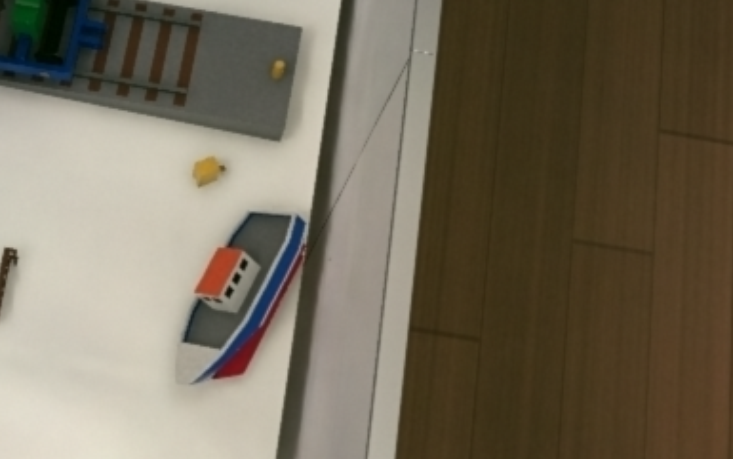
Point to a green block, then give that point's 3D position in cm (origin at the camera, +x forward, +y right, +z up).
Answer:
[31,19], at (157.5, -38.1, 23.9)

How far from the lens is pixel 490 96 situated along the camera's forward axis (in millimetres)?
2609

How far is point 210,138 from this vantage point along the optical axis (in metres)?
1.667

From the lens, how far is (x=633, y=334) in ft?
8.233

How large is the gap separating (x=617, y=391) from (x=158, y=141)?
112.9 cm

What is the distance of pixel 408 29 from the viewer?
1313 millimetres

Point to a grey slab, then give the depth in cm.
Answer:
(187,42), 166.6 cm

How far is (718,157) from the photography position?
8.718ft

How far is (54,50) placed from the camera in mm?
1612

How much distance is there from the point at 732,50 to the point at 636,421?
2.498 ft

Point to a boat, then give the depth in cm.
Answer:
(256, 259), 157.4 cm

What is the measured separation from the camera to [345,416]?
129.4 cm

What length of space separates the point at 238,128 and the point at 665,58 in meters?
1.280

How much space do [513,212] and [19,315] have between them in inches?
46.85

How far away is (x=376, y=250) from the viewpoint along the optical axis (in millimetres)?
1282

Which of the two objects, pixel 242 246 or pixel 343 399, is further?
pixel 242 246

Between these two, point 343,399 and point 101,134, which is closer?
point 343,399

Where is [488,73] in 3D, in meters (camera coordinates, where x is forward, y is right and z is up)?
(2.624, 0.223, 0.288)

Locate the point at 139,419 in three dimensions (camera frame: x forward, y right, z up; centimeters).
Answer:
(154.2, -25.1, -21.2)

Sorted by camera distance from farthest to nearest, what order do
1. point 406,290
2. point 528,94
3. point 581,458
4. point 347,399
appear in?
1. point 528,94
2. point 581,458
3. point 347,399
4. point 406,290
